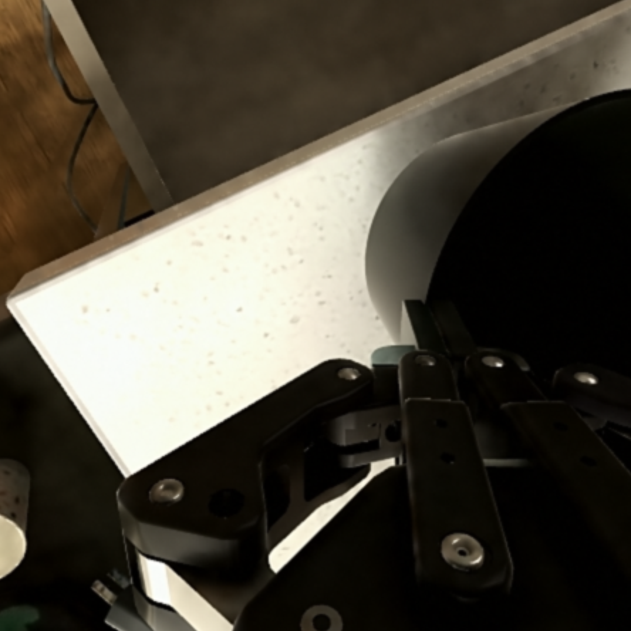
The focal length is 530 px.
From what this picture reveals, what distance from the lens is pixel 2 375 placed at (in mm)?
610

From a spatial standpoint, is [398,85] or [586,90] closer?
[586,90]

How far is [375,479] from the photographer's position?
92 mm

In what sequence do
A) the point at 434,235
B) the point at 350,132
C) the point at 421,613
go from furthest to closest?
the point at 350,132 > the point at 434,235 > the point at 421,613

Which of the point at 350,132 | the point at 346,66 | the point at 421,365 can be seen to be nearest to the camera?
the point at 421,365

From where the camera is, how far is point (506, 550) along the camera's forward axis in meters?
0.070

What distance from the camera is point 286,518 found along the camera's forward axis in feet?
0.353

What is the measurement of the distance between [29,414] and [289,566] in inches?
25.68

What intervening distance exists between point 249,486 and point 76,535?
0.729 meters

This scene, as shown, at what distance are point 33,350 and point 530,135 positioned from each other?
610 millimetres

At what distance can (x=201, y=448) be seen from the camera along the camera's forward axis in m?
0.094

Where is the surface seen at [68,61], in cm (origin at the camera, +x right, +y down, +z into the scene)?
(-46.1, -47.5, 97.2)

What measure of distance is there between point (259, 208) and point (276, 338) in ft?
0.219

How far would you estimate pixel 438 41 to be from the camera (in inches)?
15.73

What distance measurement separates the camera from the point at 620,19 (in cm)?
27.1

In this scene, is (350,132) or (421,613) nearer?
(421,613)

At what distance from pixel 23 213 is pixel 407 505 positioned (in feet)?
3.739

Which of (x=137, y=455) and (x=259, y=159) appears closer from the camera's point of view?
(x=137, y=455)

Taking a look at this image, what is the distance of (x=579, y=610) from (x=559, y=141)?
0.651 feet

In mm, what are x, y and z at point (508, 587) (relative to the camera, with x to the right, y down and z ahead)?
(23, 33, 67)

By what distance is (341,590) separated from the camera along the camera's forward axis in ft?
0.236

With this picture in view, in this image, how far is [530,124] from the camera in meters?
0.158

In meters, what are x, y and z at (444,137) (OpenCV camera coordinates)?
(0.064, -0.089, 0.263)
